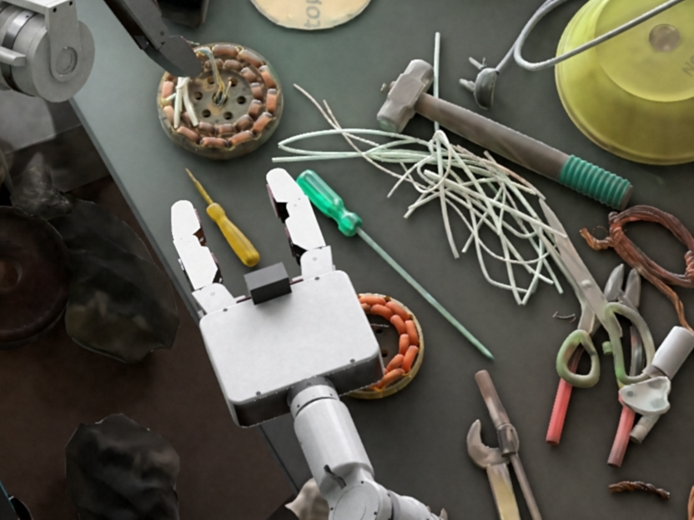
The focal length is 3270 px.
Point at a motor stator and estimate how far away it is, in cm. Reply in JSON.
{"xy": [178, 118], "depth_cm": 344.1}
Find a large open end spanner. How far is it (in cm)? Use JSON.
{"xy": [504, 488], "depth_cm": 327.1}
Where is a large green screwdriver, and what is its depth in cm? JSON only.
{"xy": [311, 187], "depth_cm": 341.0}
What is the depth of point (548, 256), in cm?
338.5
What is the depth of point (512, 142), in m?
3.410
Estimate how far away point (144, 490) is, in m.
4.036
